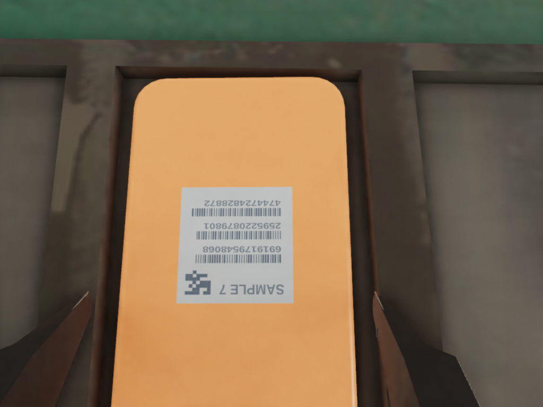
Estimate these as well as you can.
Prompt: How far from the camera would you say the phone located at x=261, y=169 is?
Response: About 15.5 centimeters.

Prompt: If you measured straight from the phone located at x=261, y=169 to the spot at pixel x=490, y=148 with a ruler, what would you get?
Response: Around 8.5 centimeters, point to point.

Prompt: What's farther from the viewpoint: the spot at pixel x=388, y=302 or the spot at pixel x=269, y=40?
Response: The more distant is the spot at pixel x=269, y=40.

